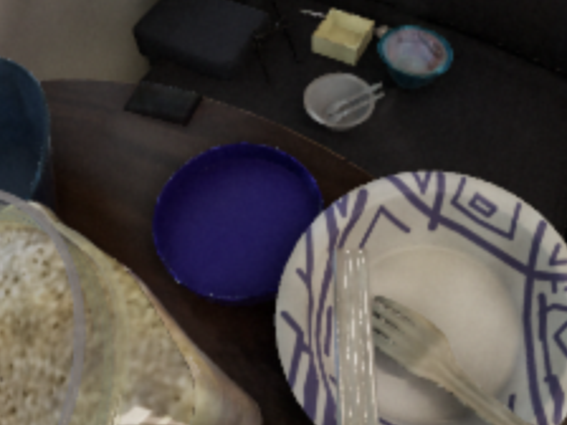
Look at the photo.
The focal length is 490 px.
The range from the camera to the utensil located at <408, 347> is 21 cm.
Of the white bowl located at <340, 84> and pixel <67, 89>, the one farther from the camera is the white bowl located at <340, 84>.
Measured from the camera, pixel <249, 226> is 27 cm away.
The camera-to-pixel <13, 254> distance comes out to 14 cm.
